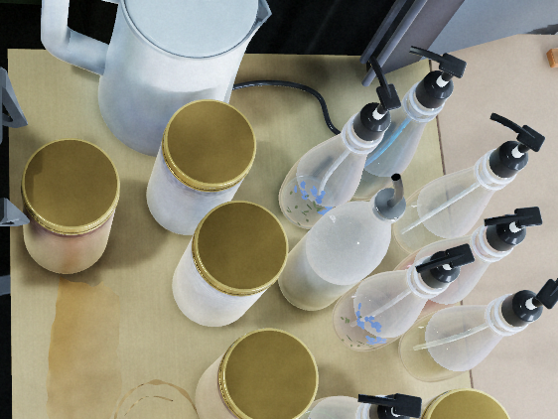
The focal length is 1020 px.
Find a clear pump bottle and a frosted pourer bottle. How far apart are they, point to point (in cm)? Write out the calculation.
Clear pump bottle: pixel (448, 332), depth: about 100.5 cm
Frosted pourer bottle: pixel (341, 260), depth: about 95.0 cm
Offset in the image plane: about 13.2 cm
Depth offset = 100.5 - 95.0 = 5.5 cm
Straight-line distance = sqrt(offset in the image plane^2 + depth offset^2) = sqrt(13.2^2 + 5.5^2) = 14.3 cm
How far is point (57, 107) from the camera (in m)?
1.133
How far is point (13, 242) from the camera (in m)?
1.083
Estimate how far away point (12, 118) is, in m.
0.906
